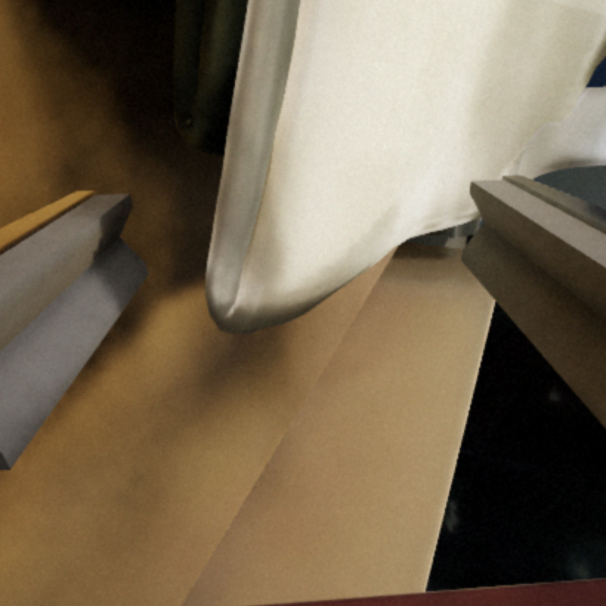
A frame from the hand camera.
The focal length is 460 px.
Estimate how far from the lens the spot at pixel (594, 252) is.
62 mm
is the spot at pixel (470, 176) behind the spot at pixel (185, 28) depth-wise
Yes or no?
Yes
Tell me the distance from the viewpoint to the spot at pixel (252, 380).
223 mm
whether the spot at pixel (583, 27) is farther from the viewer than the spot at pixel (435, 79)
Yes or no?
Yes
